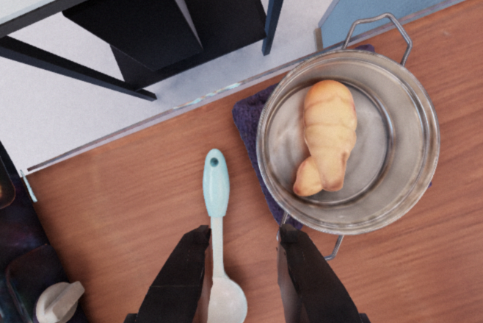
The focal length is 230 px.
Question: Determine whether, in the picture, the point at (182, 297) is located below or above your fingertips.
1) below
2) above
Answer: 1) below

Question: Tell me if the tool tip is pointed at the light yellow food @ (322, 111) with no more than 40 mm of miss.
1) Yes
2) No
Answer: 2) No

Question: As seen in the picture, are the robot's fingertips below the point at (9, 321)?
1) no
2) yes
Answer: 1) no

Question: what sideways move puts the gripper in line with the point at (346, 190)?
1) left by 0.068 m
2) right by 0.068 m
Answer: 2) right by 0.068 m

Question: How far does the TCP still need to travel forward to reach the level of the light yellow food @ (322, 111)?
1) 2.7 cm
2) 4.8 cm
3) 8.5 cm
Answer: 2) 4.8 cm

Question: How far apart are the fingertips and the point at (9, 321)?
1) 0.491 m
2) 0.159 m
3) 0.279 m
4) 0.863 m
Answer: 2) 0.159 m

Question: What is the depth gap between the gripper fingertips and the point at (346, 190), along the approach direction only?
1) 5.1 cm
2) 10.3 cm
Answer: 1) 5.1 cm

